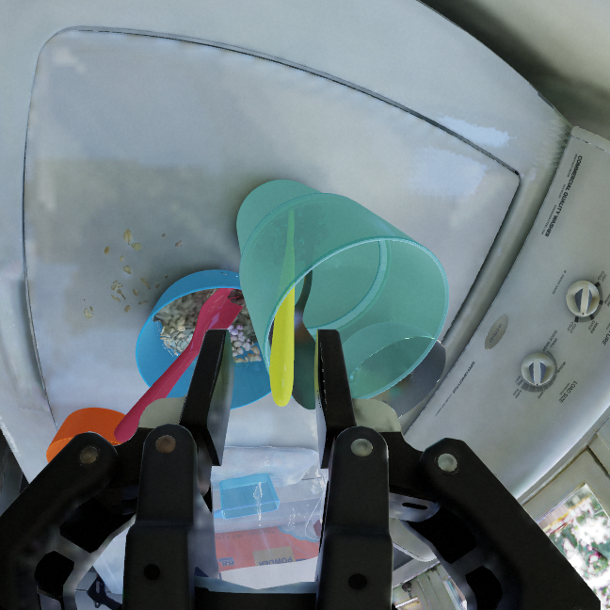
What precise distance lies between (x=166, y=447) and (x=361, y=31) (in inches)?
10.52

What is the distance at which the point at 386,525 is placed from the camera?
0.055 metres

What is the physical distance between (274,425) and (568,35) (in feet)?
1.656

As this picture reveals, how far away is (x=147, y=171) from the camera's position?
0.205 meters

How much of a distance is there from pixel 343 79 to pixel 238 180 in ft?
0.346

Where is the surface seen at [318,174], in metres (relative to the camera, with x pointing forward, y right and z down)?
(0.244, 0.010, -0.095)

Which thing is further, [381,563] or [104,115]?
[104,115]

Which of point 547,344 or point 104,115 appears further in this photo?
point 547,344

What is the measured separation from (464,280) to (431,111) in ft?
0.615

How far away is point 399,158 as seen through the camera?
0.257m

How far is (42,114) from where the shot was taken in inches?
6.28

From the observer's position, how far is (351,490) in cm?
6.1

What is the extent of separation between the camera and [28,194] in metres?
0.184

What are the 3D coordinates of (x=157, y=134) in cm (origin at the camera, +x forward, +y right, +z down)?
(19.4, -9.4, -11.1)

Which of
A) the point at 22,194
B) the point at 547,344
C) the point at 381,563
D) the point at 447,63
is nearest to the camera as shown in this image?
the point at 381,563

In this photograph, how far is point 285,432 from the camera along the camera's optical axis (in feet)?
1.320

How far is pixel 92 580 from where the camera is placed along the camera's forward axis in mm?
865

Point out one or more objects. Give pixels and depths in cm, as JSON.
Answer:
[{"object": "yellow utensil", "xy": [286, 372], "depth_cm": 10.8}, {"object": "small washer knob", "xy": [542, 368], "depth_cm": 32.3}]
